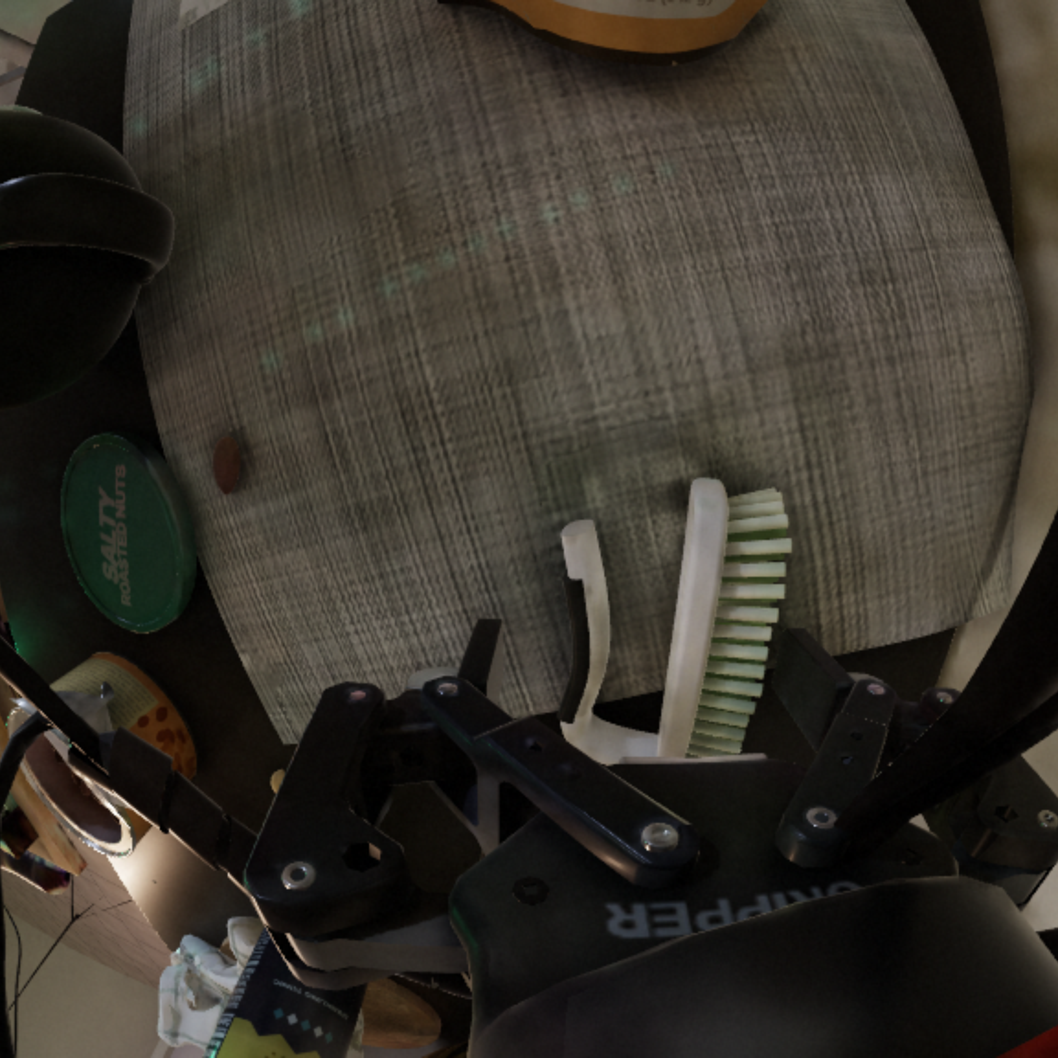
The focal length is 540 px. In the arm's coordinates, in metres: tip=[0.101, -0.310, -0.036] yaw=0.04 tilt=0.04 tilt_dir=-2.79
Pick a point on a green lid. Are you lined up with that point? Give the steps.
Green lid: at (151, 531)
Going straight down, the gripper lands at: (634, 619)
Error right in the image ≈ -0.188 m
Error up in the image ≈ 0.022 m
Image right, in the arm's axes = (cos(yaw), sin(yaw)) = (cos(0.04), sin(0.04)) = (0.999, 0.040)
Image up, in the arm's axes = (-sin(yaw), cos(yaw)) = (-0.040, 0.999)
Move = error right * image right + error up * image up = -0.188 * (0.999, 0.040) + 0.022 * (-0.040, 0.999) = (-0.189, 0.014) m
Goal = tip + move = (0.101, -0.310) + (-0.189, 0.014) = (-0.088, -0.296) m
Length of the move = sqrt((-0.189)^2 + 0.014^2) = 0.190 m
Lined up (within 0.02 m)? 0.190 >= 0.02, so no
